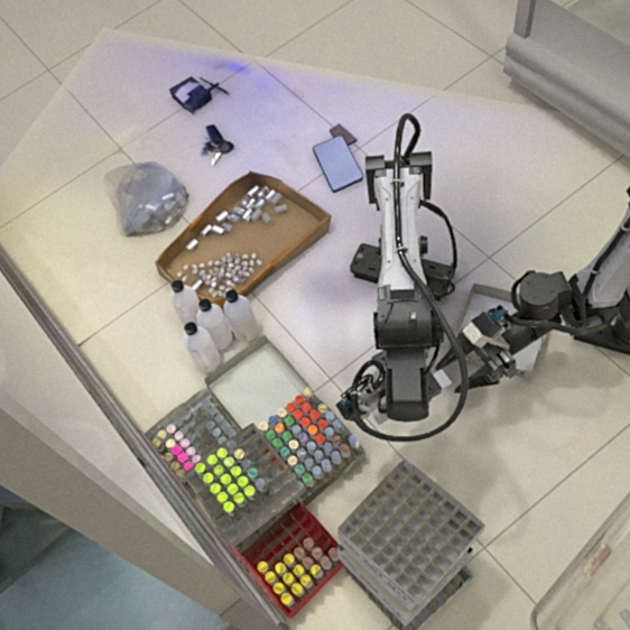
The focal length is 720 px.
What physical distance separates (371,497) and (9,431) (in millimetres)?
773

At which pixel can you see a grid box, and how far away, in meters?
(414,544), 1.029 meters

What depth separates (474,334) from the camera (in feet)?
3.64

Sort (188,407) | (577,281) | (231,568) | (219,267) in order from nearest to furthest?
(231,568), (577,281), (188,407), (219,267)

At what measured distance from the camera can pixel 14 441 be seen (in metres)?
0.36

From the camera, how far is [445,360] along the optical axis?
1.20m

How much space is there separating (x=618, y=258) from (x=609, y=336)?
294mm

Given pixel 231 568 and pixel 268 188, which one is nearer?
pixel 231 568

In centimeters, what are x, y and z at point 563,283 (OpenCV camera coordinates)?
(37.1, -4.6, 111.3)

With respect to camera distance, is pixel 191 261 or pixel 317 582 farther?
pixel 191 261

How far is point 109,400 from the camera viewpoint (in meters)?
1.24

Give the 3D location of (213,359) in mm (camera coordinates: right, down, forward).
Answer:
(-196, 86, 1382)

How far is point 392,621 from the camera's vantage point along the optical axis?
3.751ft

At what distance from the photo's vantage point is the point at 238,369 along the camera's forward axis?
4.608 ft

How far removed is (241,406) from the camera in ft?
4.47

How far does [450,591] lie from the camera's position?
112.1 cm

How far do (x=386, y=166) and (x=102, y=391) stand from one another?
24.38 inches

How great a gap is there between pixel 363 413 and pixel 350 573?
0.934 ft
